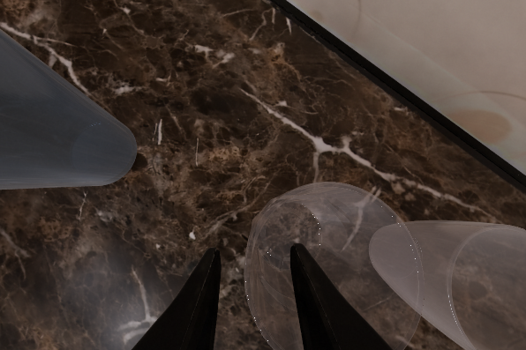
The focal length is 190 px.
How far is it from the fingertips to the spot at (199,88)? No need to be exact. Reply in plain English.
Around 7 in, I'd say.
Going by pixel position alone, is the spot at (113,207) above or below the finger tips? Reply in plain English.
In the picture, the spot at (113,207) is above the finger tips.
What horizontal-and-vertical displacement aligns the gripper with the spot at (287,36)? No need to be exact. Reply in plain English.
2 in right and 4 in up, roughly.
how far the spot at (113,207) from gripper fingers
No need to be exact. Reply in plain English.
About 6 in straight-line.
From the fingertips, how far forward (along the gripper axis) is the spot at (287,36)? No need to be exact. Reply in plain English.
Close to 8 in.
